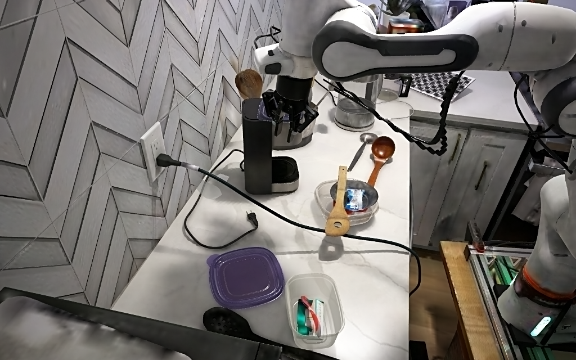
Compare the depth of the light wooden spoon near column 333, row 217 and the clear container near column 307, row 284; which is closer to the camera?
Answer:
clear container
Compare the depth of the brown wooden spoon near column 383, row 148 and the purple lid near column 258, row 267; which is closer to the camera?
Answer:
purple lid
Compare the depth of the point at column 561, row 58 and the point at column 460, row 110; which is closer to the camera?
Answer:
point at column 561, row 58
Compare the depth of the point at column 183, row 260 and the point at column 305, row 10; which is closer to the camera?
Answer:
point at column 305, row 10
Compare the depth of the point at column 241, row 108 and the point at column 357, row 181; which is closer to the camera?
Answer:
point at column 357, row 181
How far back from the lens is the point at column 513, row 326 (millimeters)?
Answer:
1008
